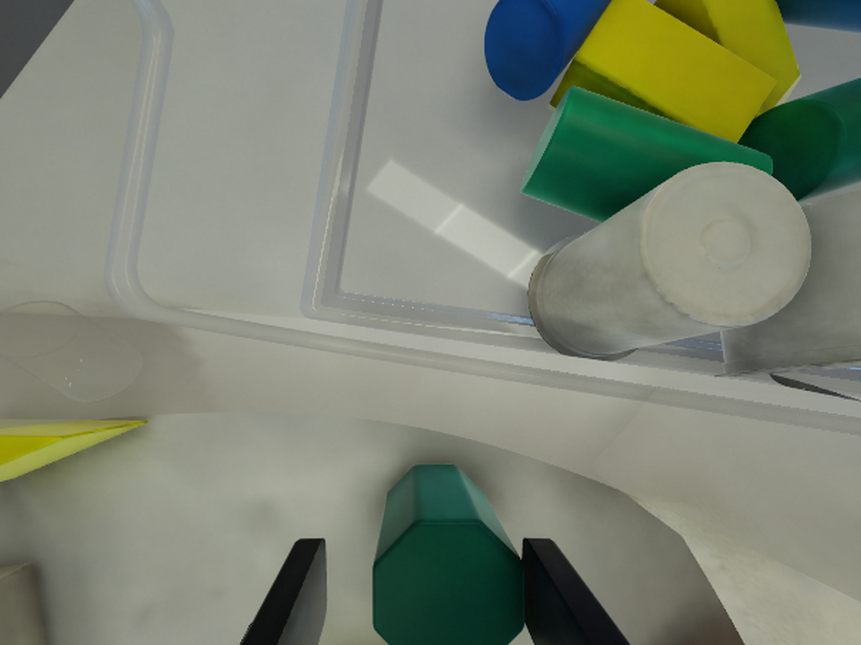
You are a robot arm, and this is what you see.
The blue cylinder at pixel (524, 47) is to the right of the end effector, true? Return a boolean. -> true
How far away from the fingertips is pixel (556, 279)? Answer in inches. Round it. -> approx. 4in
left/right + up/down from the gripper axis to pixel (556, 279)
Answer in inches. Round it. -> right: 2in / up: 3in
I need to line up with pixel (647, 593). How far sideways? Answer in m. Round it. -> right: 0.09m
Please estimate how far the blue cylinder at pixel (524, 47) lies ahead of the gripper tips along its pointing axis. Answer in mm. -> approx. 27mm
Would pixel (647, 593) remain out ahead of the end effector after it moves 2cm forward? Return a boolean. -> true
